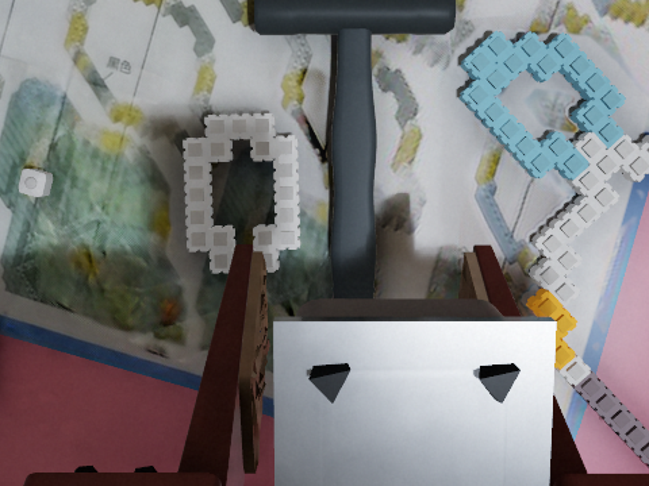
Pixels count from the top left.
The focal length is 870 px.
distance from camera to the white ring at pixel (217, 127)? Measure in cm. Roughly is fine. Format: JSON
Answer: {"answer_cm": 22}
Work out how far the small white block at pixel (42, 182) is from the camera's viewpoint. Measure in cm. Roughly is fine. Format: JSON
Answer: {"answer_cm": 22}
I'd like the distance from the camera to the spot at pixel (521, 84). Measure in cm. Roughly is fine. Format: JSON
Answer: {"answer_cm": 22}
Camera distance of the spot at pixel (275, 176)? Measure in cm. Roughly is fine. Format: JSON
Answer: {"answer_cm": 22}
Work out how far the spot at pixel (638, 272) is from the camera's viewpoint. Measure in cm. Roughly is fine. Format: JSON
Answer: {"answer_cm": 23}
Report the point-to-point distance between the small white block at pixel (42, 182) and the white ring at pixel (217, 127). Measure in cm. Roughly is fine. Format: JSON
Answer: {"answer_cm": 5}
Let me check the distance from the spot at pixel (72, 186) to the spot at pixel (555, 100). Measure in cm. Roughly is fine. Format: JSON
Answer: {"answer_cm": 13}
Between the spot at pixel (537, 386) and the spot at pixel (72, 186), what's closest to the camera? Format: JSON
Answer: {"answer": "spot at pixel (537, 386)"}
